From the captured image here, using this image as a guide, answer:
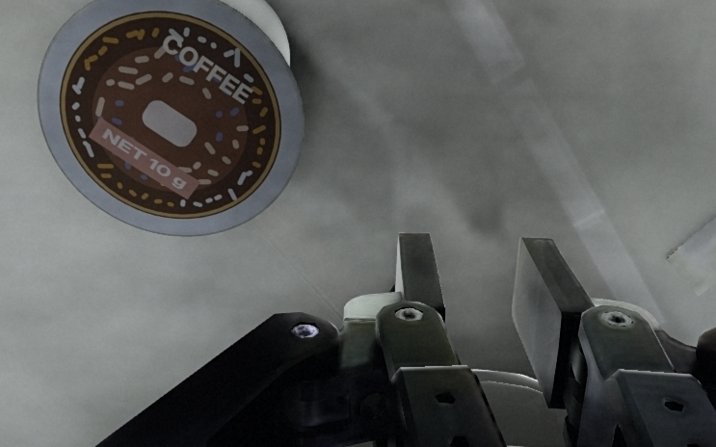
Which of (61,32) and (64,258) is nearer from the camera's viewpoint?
(61,32)

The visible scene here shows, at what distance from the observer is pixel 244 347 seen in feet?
0.38

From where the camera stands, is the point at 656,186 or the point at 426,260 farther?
the point at 656,186

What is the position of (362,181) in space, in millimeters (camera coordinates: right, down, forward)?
(1, -11, 195)

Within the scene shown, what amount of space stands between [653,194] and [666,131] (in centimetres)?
1.8

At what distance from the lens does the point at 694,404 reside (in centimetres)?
9.9

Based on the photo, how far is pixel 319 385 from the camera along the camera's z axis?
0.391 feet

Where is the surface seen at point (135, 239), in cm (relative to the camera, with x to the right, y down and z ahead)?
(-6.3, 0.4, 20.3)

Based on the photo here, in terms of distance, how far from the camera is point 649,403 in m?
0.10

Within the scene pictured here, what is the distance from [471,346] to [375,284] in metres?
0.04

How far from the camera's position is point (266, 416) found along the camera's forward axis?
0.13 metres

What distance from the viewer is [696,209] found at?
0.20 meters

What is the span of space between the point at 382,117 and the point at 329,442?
0.09 metres

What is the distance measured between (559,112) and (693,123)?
0.03m

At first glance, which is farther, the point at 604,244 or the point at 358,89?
the point at 604,244

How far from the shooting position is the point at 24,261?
20.7cm

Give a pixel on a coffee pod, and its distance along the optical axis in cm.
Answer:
[210, 101], 13.3 cm

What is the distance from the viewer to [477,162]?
19.2cm
